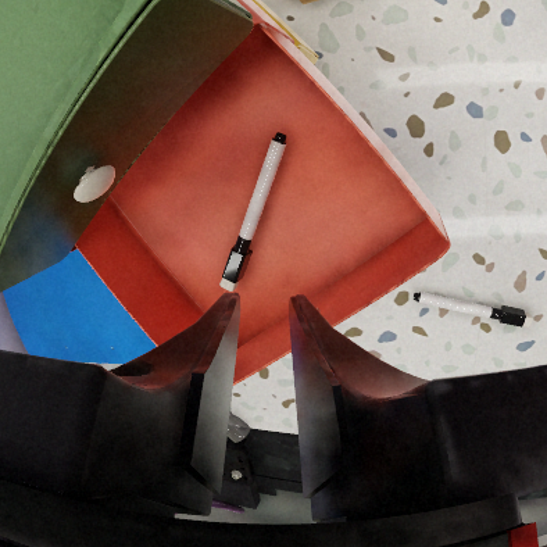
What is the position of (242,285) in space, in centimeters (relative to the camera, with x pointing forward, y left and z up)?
(28.2, 2.2, -0.8)

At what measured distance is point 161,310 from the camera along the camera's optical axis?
0.271 metres

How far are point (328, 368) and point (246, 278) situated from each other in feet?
0.660

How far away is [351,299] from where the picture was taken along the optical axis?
0.682 feet

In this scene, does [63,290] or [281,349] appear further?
[63,290]

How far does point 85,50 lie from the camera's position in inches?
3.96

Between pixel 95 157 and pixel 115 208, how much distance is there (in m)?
0.150

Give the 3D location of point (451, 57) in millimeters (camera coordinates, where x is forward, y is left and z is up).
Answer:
(245, -137, 158)

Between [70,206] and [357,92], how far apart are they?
22.4cm

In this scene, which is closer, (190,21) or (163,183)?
(190,21)

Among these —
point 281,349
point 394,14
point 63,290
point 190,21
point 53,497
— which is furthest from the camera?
point 63,290

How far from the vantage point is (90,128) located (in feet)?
0.408

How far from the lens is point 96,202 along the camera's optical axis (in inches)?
7.60

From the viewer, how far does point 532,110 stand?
0.789 feet

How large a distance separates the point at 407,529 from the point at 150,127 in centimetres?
17.5

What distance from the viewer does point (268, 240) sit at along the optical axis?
0.262m

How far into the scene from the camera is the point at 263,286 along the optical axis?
10.91 inches

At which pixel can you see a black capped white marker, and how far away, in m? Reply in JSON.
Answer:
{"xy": [469, 308], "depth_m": 0.307}
